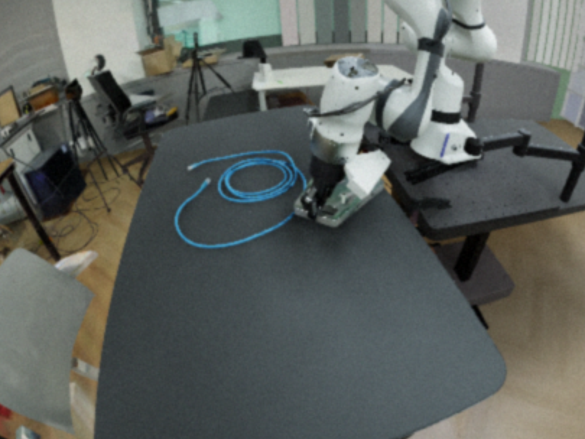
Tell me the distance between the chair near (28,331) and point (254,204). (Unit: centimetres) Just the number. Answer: 70.2
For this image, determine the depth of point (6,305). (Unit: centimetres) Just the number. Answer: 53.3
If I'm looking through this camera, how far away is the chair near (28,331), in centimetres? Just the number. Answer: 55.9
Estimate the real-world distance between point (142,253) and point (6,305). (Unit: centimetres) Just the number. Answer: 42.0
